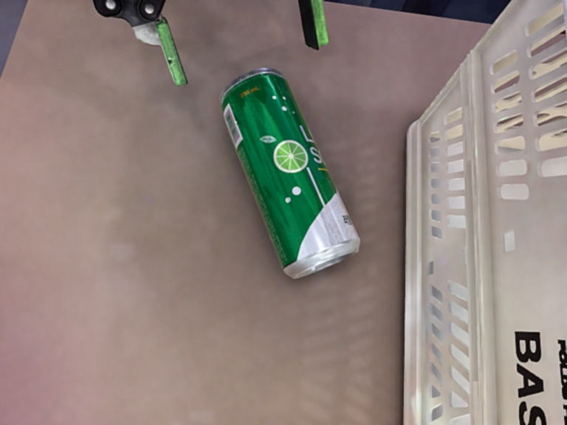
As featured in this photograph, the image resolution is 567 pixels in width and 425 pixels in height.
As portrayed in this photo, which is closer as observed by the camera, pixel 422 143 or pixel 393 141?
pixel 422 143

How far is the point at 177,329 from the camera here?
26.4 centimetres

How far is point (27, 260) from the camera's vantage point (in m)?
0.27

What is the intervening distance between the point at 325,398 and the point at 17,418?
18.9cm

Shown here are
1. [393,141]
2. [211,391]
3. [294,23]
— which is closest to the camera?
[211,391]

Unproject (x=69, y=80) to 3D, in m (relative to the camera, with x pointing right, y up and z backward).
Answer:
(-0.165, 0.102, -0.309)

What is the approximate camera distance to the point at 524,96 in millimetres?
174

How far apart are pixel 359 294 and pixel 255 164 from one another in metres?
0.12

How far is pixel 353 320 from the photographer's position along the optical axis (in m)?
0.27

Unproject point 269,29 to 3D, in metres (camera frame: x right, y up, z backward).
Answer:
(-0.012, 0.153, -0.335)

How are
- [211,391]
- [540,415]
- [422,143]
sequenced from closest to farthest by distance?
[540,415] < [211,391] < [422,143]

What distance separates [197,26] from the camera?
0.33 metres

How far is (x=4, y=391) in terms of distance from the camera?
247 mm

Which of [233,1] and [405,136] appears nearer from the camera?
[405,136]

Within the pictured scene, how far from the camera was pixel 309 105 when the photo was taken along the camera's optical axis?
0.32 m

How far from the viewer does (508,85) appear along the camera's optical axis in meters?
0.34

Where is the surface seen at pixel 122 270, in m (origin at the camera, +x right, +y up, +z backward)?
(-0.110, -0.039, -0.272)

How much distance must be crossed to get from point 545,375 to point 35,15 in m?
0.41

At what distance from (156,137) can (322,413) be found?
0.740 feet

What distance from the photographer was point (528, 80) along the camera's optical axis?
17.2 centimetres

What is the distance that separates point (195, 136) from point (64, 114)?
0.10 meters

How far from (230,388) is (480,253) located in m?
0.17
